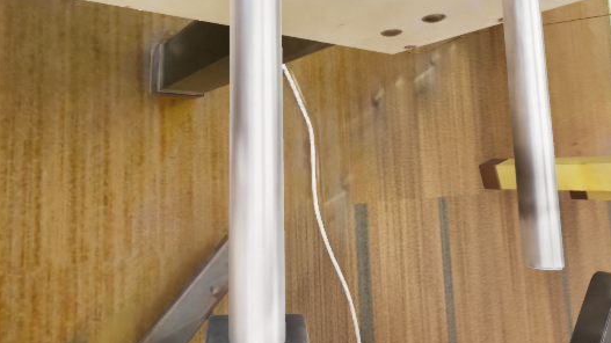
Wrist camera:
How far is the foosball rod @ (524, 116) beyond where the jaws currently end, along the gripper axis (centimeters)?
8.1 centimeters

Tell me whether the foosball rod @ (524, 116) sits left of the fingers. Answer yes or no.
no

